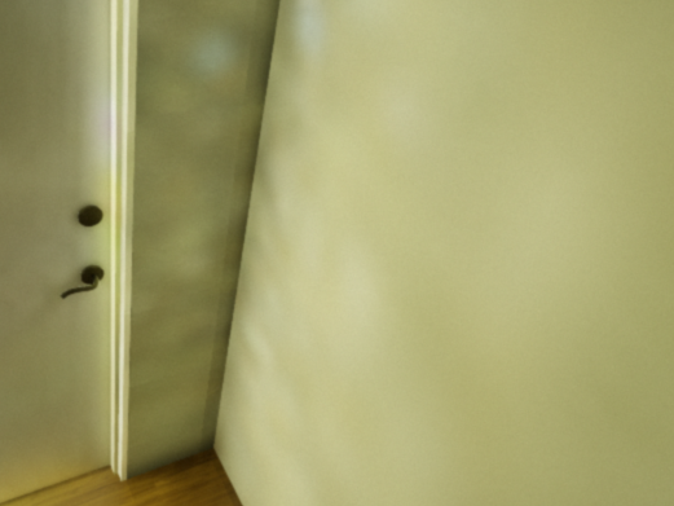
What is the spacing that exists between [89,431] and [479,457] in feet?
4.93

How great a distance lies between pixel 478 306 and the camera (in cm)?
119.3

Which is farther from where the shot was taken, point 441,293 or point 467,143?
point 441,293

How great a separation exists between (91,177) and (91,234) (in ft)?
0.58

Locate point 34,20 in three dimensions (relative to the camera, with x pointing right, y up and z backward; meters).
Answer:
(-0.610, 0.470, -1.394)

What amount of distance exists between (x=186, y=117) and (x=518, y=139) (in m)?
0.88

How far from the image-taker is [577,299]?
1004 millimetres

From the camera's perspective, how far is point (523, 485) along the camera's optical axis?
3.885ft

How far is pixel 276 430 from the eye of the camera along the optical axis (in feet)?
6.77

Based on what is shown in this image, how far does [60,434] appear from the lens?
222.9 cm

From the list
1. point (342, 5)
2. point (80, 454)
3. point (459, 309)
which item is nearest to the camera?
point (459, 309)

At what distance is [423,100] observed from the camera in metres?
1.21

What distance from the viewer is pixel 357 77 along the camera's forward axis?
1.36 metres

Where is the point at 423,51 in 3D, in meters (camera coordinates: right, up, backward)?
(0.151, 0.351, -1.184)

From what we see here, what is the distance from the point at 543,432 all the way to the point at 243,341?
120.6 centimetres

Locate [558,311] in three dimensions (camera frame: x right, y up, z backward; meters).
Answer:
(0.338, -0.089, -1.040)

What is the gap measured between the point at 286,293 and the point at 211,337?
1.578 ft

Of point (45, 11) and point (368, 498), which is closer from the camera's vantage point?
point (45, 11)

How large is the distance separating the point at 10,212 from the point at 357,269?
0.84 metres

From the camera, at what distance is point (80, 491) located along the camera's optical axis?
2378 mm

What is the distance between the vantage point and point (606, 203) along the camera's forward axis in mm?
930

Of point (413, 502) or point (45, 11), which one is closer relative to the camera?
point (45, 11)

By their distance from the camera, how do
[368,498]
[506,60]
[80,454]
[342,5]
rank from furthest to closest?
[80,454] > [368,498] > [342,5] > [506,60]
